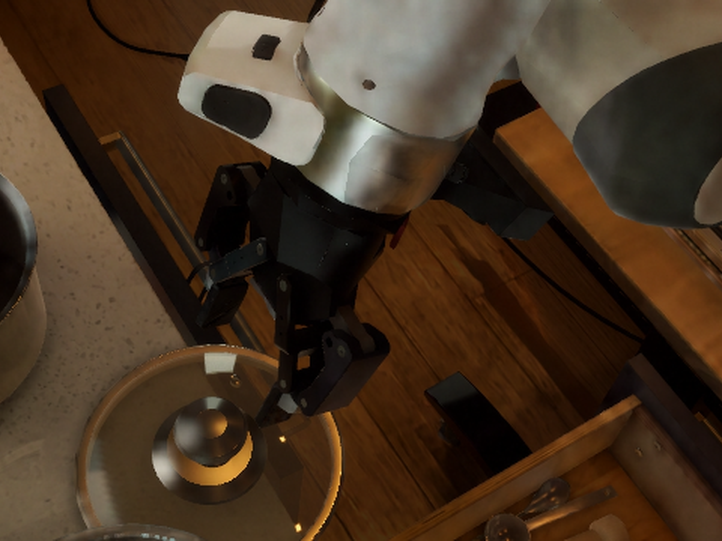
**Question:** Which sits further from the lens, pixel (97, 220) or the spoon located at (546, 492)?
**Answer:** The spoon located at (546, 492)

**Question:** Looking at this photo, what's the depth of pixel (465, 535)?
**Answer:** About 103.5 cm

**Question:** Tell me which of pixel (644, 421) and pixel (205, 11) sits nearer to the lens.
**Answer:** Pixel (644, 421)

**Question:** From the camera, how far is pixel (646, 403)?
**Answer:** About 102.9 cm

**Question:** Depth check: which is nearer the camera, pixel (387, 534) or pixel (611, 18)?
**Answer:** Pixel (611, 18)

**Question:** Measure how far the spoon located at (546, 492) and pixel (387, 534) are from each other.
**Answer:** About 64.3 cm

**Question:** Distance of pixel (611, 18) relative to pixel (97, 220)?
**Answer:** About 48.8 cm

